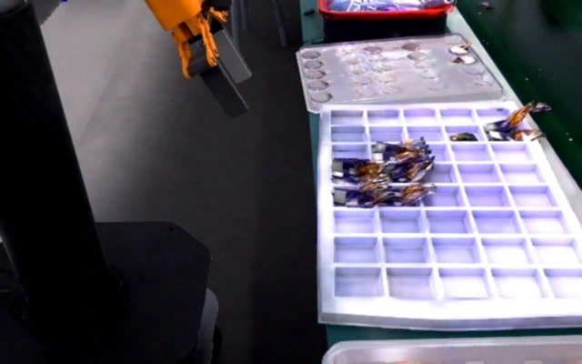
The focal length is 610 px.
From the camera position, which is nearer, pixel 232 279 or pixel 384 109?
pixel 384 109

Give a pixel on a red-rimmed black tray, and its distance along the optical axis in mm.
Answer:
(338, 27), 1251 mm

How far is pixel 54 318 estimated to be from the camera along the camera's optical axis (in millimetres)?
1113

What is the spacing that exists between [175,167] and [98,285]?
3.844ft

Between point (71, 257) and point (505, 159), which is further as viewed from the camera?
point (71, 257)

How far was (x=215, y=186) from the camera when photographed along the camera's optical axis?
7.119ft

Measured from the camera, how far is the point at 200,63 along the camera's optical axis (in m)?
0.570

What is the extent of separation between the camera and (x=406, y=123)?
1.008 metres

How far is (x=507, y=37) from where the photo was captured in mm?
1308

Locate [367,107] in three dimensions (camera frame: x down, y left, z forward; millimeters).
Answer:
(-126, -130, 1029)

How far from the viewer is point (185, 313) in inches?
45.27

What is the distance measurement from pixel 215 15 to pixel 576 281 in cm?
50.7

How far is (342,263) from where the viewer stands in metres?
0.722

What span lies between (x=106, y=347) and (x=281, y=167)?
1247 mm

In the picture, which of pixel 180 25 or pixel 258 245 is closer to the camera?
pixel 180 25

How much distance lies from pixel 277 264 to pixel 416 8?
89.0 cm

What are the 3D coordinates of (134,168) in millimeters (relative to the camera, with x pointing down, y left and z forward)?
(-49, 588, 2277)

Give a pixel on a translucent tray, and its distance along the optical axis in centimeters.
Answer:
[326, 71], 115.0 centimeters

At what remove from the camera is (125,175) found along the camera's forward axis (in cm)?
224.4
